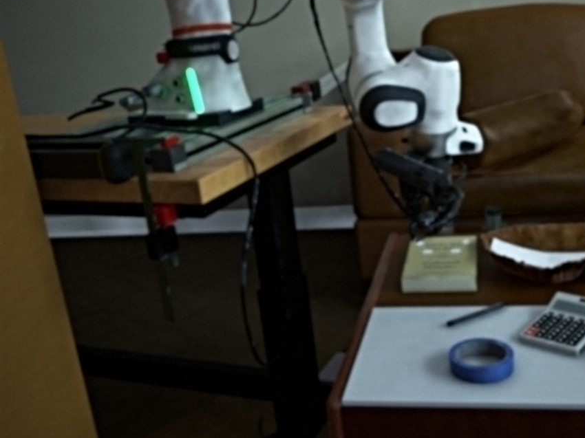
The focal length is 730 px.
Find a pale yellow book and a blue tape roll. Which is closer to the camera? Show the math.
Pale yellow book: pixel (447, 254), depth: about 143.1 cm
Blue tape roll: pixel (508, 368), depth: about 101.8 cm
Compare the depths: 101.8 < 143.1
Answer: blue tape roll
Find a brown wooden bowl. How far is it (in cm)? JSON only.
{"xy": [533, 238], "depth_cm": 148.3}
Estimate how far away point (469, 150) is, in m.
1.29
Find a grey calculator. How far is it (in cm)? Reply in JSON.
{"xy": [559, 326], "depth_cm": 111.6}
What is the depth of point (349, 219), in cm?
316.5
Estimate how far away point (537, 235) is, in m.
1.49
